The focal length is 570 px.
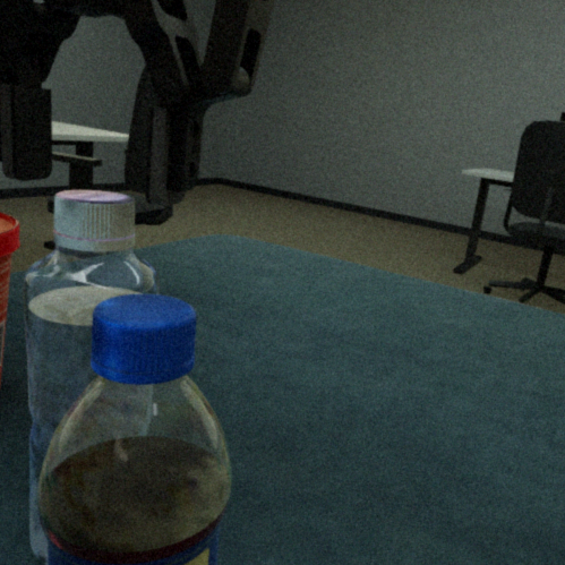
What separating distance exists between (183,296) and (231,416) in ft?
0.90

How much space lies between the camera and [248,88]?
22.7 centimetres

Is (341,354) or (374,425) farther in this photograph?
(341,354)

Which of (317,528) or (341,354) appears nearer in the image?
(317,528)

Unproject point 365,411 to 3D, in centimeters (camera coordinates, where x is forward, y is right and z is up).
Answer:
(45.5, 6.7, -10.3)

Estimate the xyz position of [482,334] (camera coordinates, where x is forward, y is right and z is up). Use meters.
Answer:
(0.657, 0.236, -0.061)

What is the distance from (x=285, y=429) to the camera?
418 millimetres

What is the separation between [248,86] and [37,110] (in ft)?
0.30

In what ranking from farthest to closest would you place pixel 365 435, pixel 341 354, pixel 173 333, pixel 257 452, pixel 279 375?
pixel 341 354 → pixel 279 375 → pixel 365 435 → pixel 257 452 → pixel 173 333

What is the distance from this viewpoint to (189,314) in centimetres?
17.6

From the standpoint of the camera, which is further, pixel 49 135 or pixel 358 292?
pixel 358 292

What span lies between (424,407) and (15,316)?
0.39m

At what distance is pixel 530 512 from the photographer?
34.9cm

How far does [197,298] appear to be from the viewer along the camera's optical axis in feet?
2.22

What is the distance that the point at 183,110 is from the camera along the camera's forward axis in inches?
8.74

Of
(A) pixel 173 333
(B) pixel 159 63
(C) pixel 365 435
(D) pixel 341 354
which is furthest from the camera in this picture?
(D) pixel 341 354

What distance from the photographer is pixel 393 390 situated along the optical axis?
0.50m

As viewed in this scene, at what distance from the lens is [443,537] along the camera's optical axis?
0.32 m

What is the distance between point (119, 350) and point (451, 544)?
0.24 meters

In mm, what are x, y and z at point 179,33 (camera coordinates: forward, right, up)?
(221, -38, 93)

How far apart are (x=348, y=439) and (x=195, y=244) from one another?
57.5 cm

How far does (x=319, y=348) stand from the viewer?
571 mm

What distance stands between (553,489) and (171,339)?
32.2 centimetres
